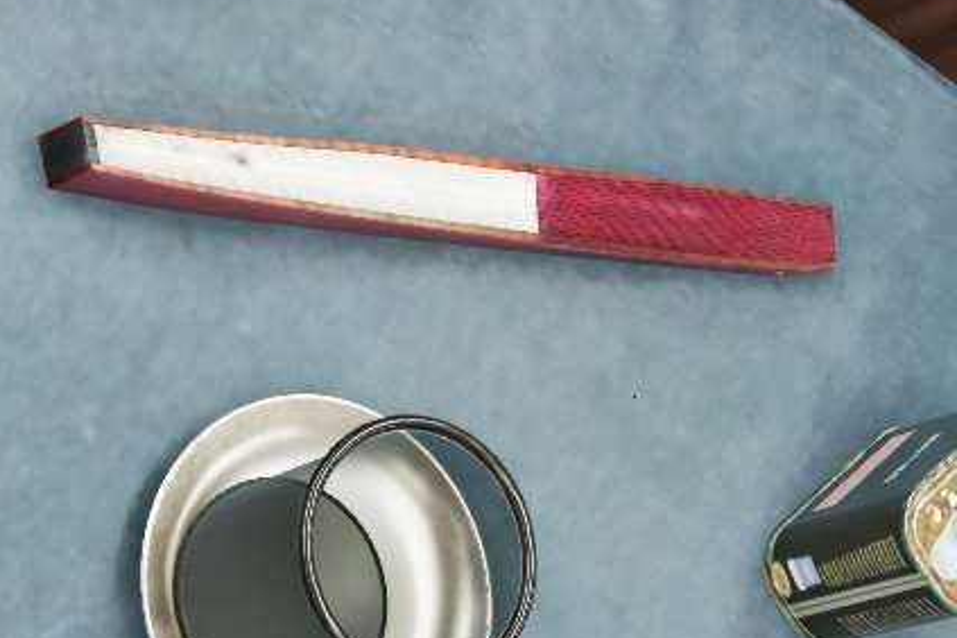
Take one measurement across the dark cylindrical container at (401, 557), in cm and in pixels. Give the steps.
True size: about 13.0 cm
Edges: (172, 598), (533, 530)
Size in the image = sqrt((533 - 172)^2 + (598 - 530)^2) = 367 px
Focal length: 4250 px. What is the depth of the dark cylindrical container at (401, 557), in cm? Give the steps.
Depth = focal length * true size / size in the image = 4250 * 13.0 / 367 = 150.5 cm
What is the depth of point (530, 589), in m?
1.426
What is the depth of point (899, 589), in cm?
153.7
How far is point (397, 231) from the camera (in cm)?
153.9
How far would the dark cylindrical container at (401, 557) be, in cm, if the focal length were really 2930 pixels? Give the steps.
Depth = focal length * true size / size in the image = 2930 * 13.0 / 367 = 103.8 cm
